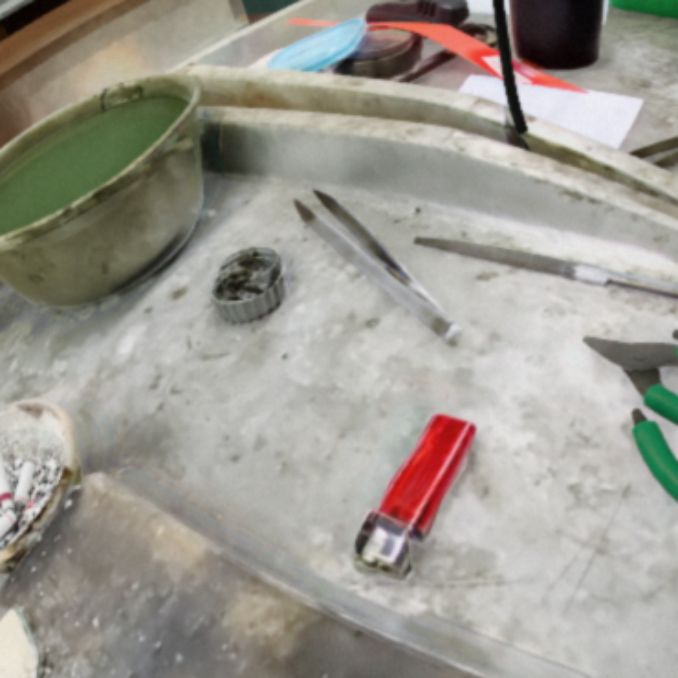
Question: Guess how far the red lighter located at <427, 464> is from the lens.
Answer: 24.6 centimeters

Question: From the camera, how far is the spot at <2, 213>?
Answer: 38.0 centimeters

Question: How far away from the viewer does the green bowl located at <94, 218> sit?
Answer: 34.5 centimeters

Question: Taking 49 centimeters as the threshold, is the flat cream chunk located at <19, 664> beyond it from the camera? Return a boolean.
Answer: false

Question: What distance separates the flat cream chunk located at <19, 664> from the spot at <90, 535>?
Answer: 5.9 centimeters

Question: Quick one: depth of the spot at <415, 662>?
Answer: 17.1 centimeters

